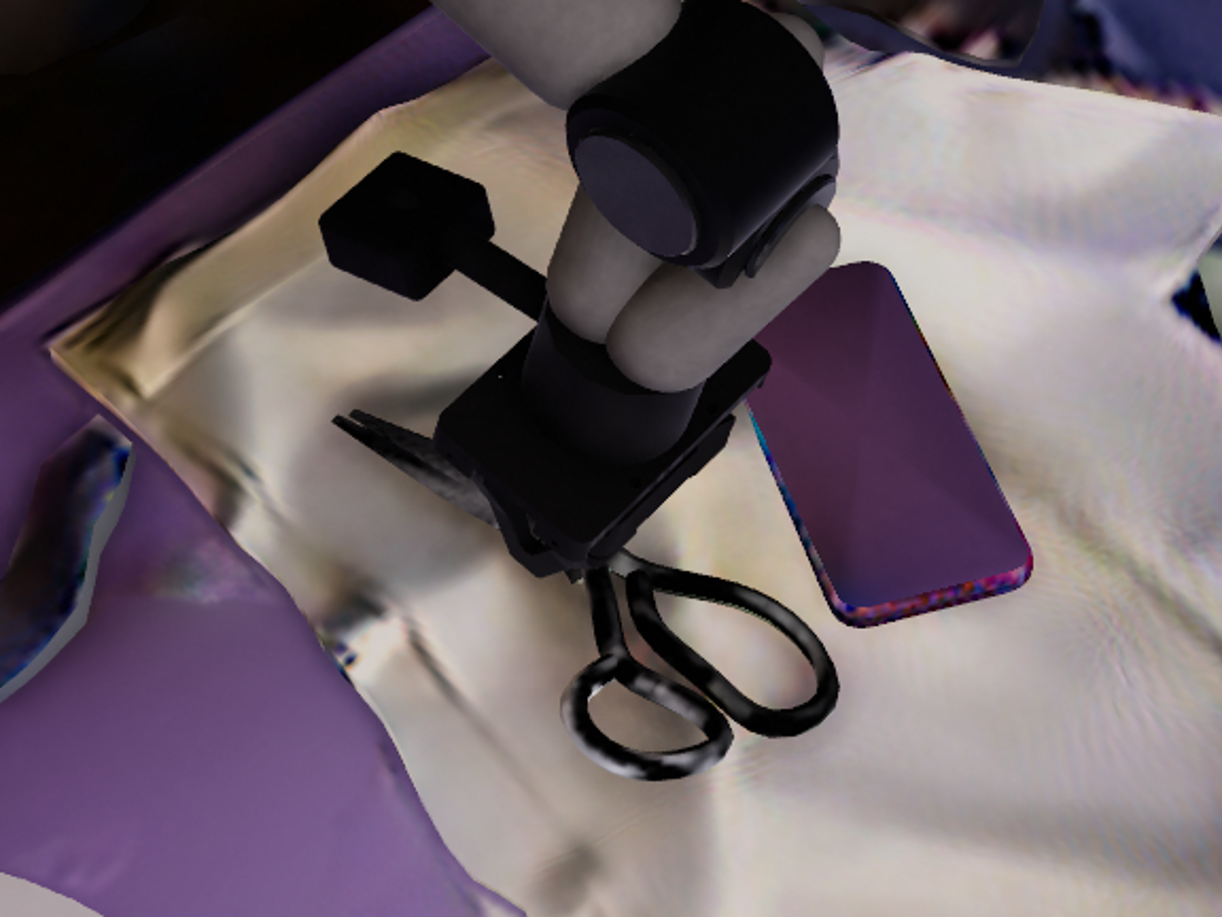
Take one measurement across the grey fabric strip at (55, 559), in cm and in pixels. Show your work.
Physical size ≈ 3.1 cm
Edge pixels: (15, 546), (97, 574)
Size in the image = √((97 − 15)² + (574 − 546)²) = 87 px
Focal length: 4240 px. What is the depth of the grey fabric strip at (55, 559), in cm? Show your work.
Distance from the camera = focal length × physical size / size in the image = 4240 × 3.1 / 87 = 151.1 cm
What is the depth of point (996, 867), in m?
1.397
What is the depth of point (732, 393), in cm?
139.1
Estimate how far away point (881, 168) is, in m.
1.591
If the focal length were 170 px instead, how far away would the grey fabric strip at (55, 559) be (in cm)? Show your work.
Distance from the camera = focal length × physical size / size in the image = 170 × 3.1 / 87 = 6.1 cm
